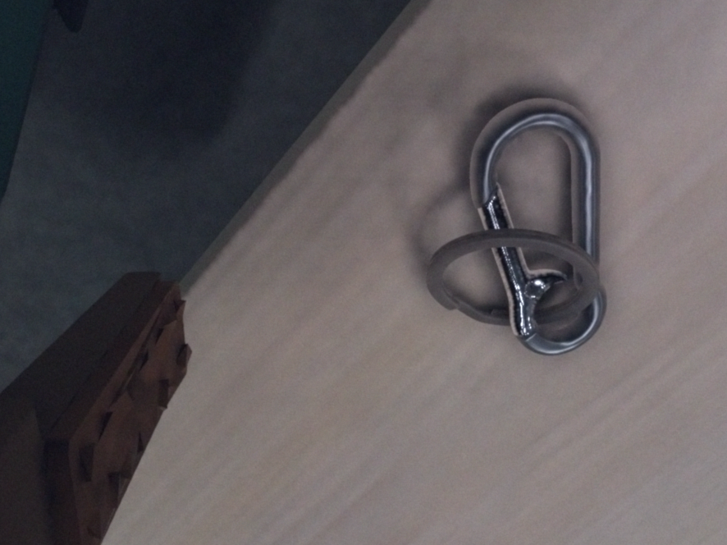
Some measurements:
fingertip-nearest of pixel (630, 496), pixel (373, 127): pixel (373, 127)
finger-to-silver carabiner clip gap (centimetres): 5.1
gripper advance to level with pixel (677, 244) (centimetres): 5.4
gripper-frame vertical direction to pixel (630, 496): down
